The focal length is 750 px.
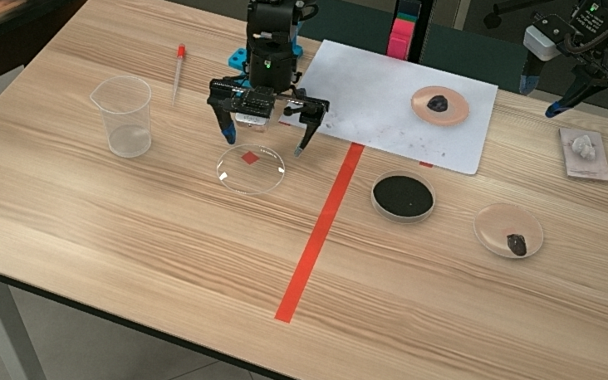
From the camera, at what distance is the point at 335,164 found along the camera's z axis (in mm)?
1083

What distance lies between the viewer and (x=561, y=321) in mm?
935

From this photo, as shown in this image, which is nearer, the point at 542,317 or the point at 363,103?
the point at 542,317

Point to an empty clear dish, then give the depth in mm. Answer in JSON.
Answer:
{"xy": [241, 164], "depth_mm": 1061}

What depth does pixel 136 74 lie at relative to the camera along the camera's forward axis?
1.183m

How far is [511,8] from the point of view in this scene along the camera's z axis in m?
2.521

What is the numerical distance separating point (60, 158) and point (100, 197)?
0.097m

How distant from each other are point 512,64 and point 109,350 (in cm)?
109.1

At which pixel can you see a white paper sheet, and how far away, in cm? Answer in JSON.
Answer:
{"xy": [378, 125], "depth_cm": 113.9}

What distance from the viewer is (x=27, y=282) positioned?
0.917 metres

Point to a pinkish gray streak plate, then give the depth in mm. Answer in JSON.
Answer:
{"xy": [568, 135], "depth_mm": 1147}

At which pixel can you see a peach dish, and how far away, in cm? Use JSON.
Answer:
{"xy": [460, 107], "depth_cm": 117.6}

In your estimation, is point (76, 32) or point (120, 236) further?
point (76, 32)

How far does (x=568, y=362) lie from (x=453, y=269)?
0.575ft

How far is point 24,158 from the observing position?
105.1 cm

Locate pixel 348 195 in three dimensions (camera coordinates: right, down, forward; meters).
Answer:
(0.062, 0.008, 1.046)

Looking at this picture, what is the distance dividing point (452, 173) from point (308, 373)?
0.385 meters

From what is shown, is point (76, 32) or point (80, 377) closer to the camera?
point (76, 32)

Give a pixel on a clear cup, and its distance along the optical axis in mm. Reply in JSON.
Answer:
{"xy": [129, 133], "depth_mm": 1024}

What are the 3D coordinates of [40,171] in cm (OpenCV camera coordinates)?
(-36.7, -2.6, 103.6)

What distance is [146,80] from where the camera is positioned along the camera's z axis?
117.4cm

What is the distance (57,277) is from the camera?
924mm
